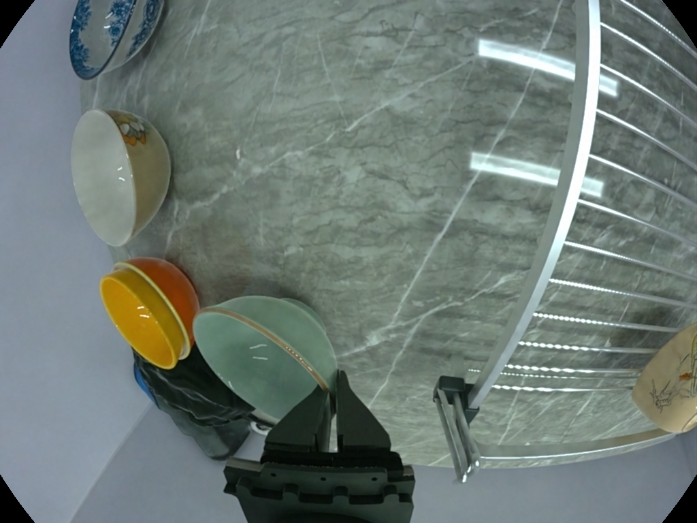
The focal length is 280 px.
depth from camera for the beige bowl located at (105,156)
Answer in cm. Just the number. 18.2
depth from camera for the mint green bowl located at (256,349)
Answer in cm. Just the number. 22.7
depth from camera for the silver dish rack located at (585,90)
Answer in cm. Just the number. 6.4
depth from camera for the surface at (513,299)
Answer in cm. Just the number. 18.7
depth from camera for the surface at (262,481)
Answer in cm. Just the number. 8.8
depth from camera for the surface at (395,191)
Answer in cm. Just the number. 17.4
